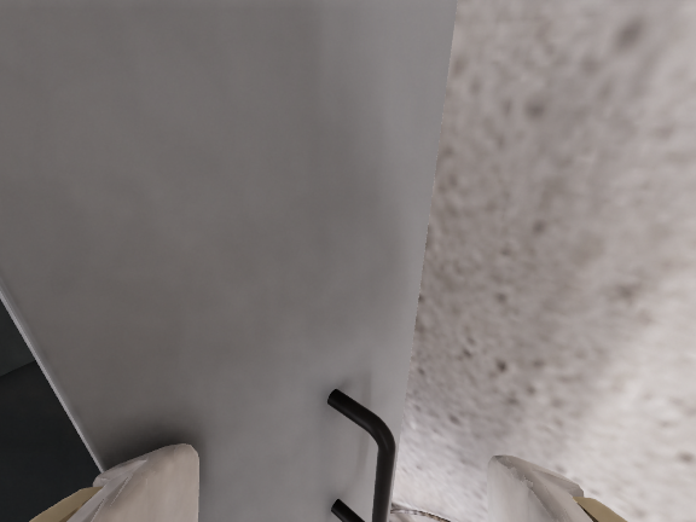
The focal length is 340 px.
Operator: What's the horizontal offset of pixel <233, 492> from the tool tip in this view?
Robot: Left 0.036 metres.
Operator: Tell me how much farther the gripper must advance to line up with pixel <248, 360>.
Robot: 0.007 metres.
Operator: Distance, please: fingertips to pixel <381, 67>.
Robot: 0.119 metres.
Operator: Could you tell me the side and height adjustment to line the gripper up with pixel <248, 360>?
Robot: Left 0.027 metres / up 0.031 metres.
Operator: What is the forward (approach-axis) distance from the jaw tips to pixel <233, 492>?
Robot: 0.022 metres.
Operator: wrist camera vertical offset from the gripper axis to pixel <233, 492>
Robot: Down 0.015 metres.
